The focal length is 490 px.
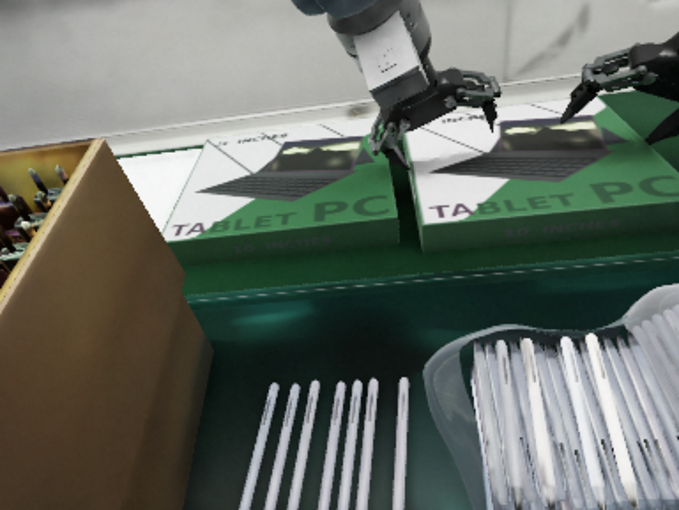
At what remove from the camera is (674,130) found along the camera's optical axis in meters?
0.555

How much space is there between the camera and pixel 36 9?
29.09 inches

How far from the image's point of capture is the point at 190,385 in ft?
1.329

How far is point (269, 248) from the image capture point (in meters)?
0.558

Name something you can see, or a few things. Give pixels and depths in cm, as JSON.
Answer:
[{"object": "loose stylus", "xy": [372, 399], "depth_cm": 40.1}]

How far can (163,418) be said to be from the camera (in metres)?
0.352

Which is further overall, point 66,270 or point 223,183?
point 223,183

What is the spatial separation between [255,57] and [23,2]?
352 mm

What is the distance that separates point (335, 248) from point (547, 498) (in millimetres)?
327

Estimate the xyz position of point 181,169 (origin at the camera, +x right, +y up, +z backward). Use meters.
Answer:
(-0.235, 0.127, -0.725)

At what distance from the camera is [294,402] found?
1.347ft

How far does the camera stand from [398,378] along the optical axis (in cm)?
42.3

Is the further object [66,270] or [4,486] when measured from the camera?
[66,270]

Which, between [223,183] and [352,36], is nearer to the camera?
[352,36]

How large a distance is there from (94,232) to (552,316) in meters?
0.377

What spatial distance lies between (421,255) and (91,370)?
14.04 inches

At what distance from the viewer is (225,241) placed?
21.73 inches

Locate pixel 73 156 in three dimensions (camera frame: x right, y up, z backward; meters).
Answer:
(-0.169, 0.062, -0.309)
